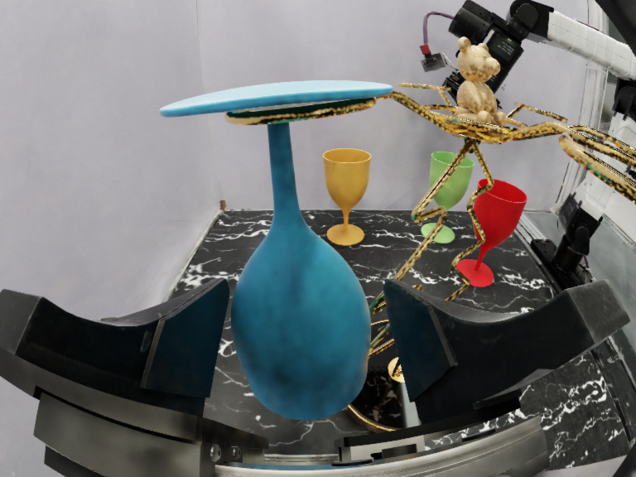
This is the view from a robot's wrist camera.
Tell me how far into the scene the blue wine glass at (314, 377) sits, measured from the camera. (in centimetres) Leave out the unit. 11.4
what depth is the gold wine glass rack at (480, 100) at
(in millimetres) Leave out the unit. 111
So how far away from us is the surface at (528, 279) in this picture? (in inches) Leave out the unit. 16.2
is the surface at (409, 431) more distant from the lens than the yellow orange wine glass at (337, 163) No
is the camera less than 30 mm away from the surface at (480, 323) No
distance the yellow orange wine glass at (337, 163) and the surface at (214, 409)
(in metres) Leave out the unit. 0.392
